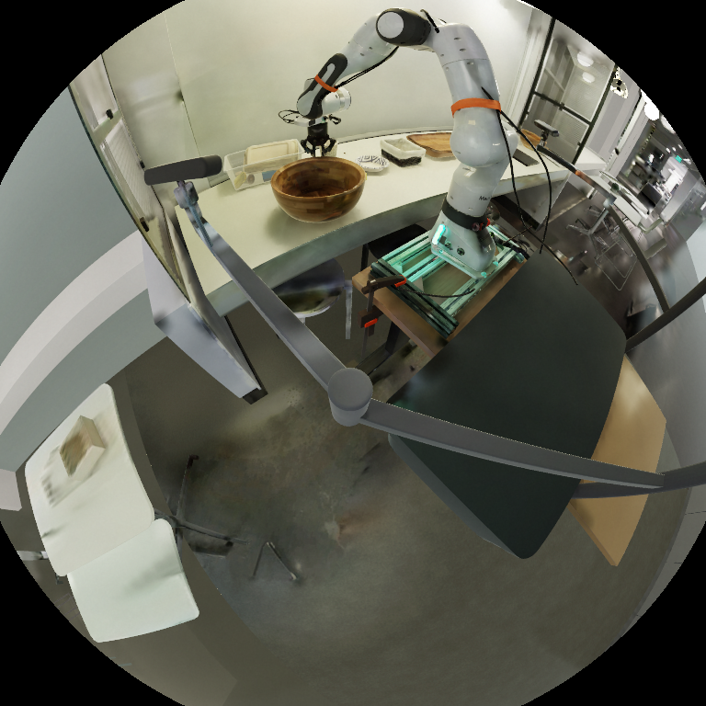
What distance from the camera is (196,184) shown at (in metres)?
0.887

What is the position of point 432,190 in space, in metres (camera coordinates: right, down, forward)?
(0.329, -0.671, 0.942)

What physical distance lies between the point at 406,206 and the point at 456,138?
1.753 ft

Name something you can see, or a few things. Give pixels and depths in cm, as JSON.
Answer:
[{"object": "open box", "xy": [82, 448], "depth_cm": 47.7}, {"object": "large wooden bowl", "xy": [299, 189], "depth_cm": 83.7}]

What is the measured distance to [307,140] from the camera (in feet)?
2.528

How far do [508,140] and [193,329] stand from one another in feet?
3.202

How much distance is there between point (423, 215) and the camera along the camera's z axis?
1.001 metres

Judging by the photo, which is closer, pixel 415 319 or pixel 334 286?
pixel 415 319

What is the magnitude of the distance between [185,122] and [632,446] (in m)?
1.961

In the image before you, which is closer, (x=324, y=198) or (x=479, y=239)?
(x=479, y=239)

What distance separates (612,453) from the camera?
488mm

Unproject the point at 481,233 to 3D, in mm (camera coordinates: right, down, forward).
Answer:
(336, -312, 604)

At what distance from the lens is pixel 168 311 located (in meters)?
0.630

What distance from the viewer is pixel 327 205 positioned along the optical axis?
681 mm

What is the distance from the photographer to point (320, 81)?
18.01 inches

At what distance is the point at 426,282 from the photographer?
710mm

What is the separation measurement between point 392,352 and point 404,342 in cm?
8.2

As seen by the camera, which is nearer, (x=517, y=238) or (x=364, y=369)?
(x=517, y=238)
